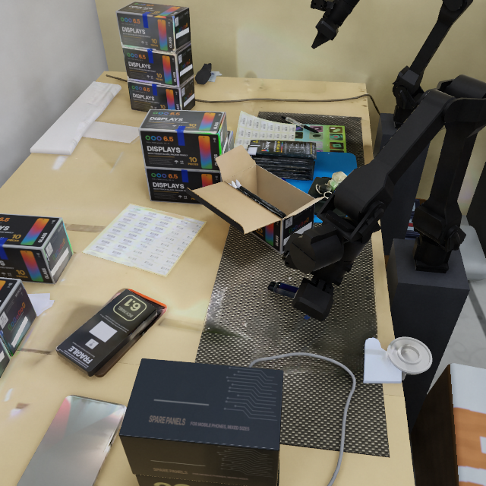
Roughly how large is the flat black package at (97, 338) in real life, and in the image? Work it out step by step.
Real size ≈ 17.4 cm
Opposite edges: (71, 364), (141, 298)
Size in pixels = sqrt((141 - 71)^2 + (364 - 298)^2) = 96 px
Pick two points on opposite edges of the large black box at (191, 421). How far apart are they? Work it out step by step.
Real size ≈ 18.1 cm
Opposite edges: (124, 416), (280, 429)
Size in pixels = sqrt((280 - 124)^2 + (429 - 416)^2) = 157 px
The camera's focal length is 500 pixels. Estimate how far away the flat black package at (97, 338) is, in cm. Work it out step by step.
Depth = focal length * real size / size in pixels = 500 * 17.4 / 96 = 90.6 cm
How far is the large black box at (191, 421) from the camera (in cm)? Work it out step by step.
Depth = focal length * real size / size in pixels = 500 * 18.1 / 157 = 57.6 cm
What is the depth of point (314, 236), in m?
0.724
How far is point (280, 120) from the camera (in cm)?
154.1
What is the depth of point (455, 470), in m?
1.151
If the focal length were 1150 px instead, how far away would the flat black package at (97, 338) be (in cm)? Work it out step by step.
Depth = focal length * real size / size in pixels = 1150 * 17.4 / 96 = 208.4 cm
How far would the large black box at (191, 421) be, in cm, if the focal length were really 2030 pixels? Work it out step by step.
Depth = focal length * real size / size in pixels = 2030 * 18.1 / 157 = 234.0 cm
